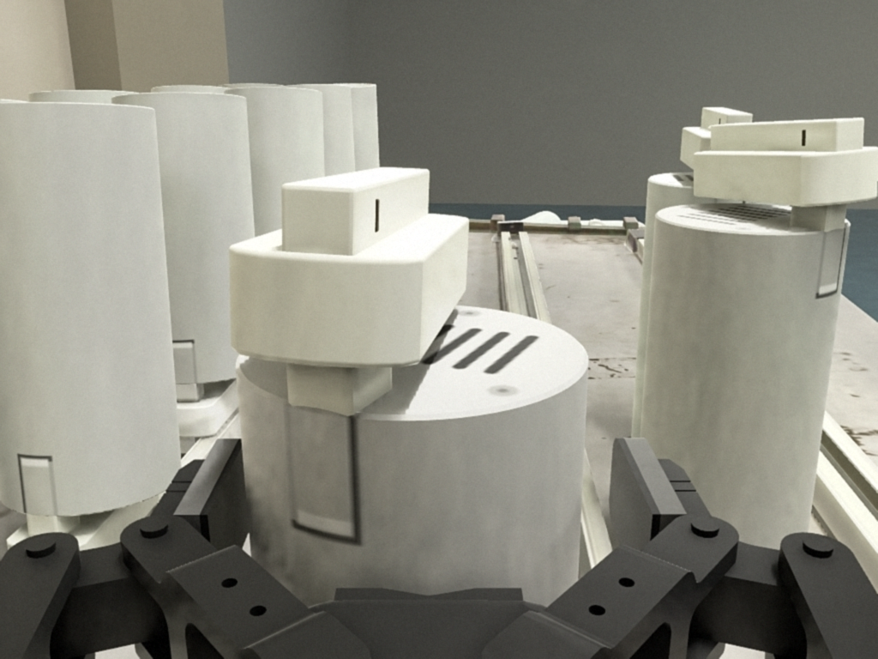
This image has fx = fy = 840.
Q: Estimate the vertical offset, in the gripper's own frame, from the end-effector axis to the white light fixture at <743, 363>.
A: 20 mm down
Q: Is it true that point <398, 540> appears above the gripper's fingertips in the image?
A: no
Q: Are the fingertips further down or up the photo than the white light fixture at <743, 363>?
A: down
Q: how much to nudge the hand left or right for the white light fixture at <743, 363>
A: 120 mm right
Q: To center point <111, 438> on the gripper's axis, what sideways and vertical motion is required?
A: 132 mm left / 53 mm down
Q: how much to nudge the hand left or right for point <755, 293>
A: 122 mm right
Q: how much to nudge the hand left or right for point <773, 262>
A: 127 mm right
